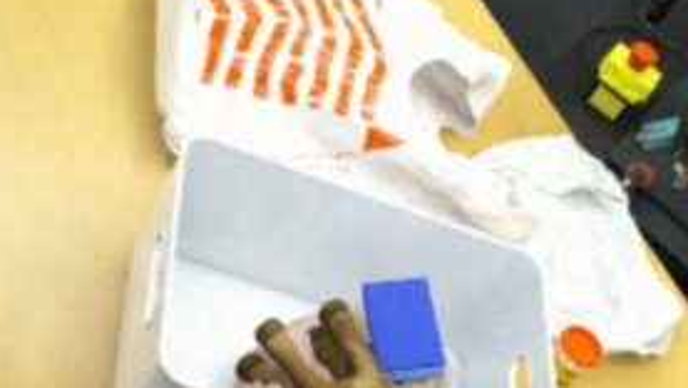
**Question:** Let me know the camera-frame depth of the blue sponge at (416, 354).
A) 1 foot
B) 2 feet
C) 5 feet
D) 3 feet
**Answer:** C

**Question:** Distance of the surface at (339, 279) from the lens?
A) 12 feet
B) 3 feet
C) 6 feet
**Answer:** C

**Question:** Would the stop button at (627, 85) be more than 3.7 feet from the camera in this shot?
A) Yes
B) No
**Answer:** A

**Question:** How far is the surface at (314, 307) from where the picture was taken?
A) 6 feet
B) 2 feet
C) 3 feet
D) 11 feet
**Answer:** A

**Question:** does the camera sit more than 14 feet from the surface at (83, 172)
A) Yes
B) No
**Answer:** B

